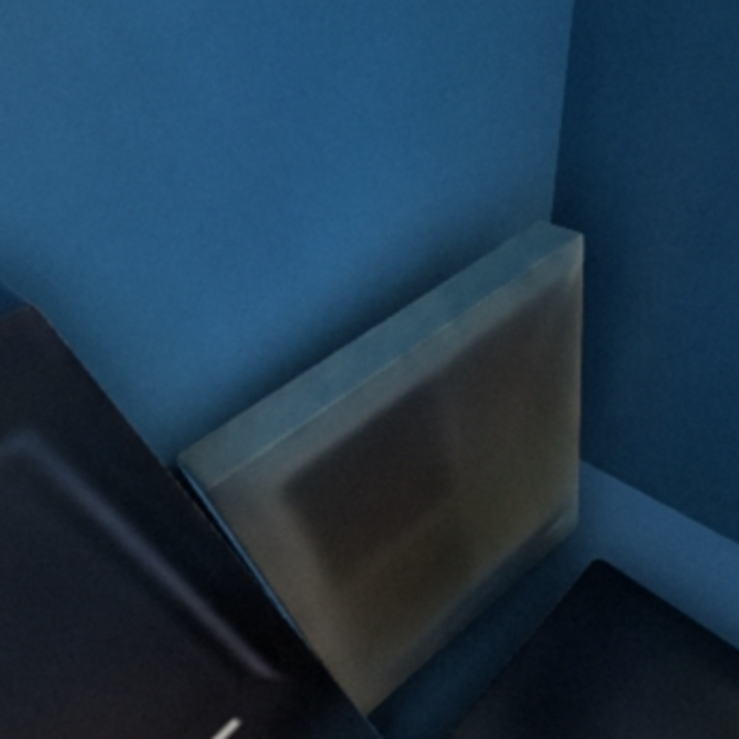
[request] Let me know whether the small eyeshadow palette at column 414, row 408 is farther from the camera than 59 millimeters.
a: No
b: Yes
[reply] b
[request] So which is further, pixel column 624, row 493 or pixel column 641, row 686?
a: pixel column 641, row 686
b: pixel column 624, row 493
[reply] b
[request] I want to know how far pixel column 658, row 543 is from the camera.
a: 25 millimeters
b: 118 millimeters
c: 54 millimeters
[reply] b
[request] Would you say pixel column 431, row 483 sits under 180 millimeters away from the camera?
a: Yes
b: No
[reply] a
[request] Guess how far pixel column 326, row 703 is from the lens.
a: 124 millimeters
b: 45 millimeters
c: 75 millimeters
d: 206 millimeters
[reply] c
[request] What's the camera's distance to pixel column 414, row 322?
a: 136 millimeters
b: 76 millimeters
c: 42 millimeters
[reply] b
[request] Find the real distance, not the image one, between pixel column 568, row 253 and the small eyeshadow palette at column 414, row 408.
a: 48 millimeters
b: 20 millimeters
c: 31 millimeters
[reply] c
[request] depth from camera for pixel column 568, row 253
a: 83 millimeters
b: 53 millimeters
[reply] a
